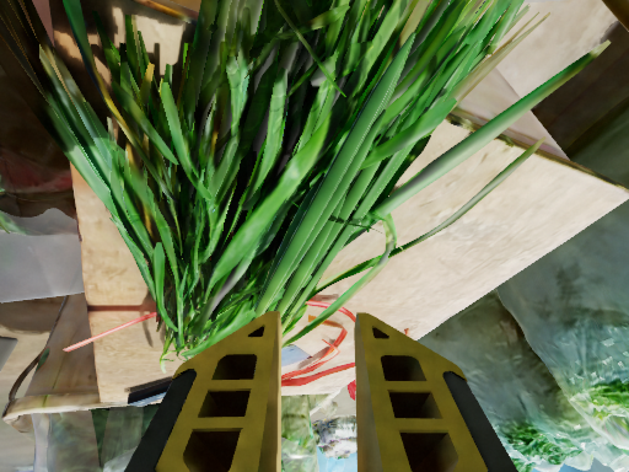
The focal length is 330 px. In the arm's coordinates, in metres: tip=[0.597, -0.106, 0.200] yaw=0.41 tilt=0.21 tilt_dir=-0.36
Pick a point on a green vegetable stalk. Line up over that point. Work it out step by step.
Green vegetable stalk: pixel (365, 135)
Where the gripper would land: (287, 145)
Error right in the picture ≈ 0.031 m
Error up in the picture ≈ 0.029 m
Picture right, in the arm's axes = (cos(yaw), sin(yaw)) = (cos(0.41), sin(0.41)) = (0.917, 0.399)
Picture up, in the arm's axes = (-sin(yaw), cos(yaw)) = (-0.399, 0.917)
Move = error right * picture right + error up * picture up = 0.031 * (0.917, 0.399) + 0.029 * (-0.399, 0.917) = (0.017, 0.039) m
New position = tip + move = (0.597, -0.106) + (0.017, 0.039) = (0.614, -0.067) m
Length of the move = sqrt(0.017^2 + 0.039^2) = 0.043 m
Lined up to begin with (within 0.02 m)? 0.043 >= 0.02, so no
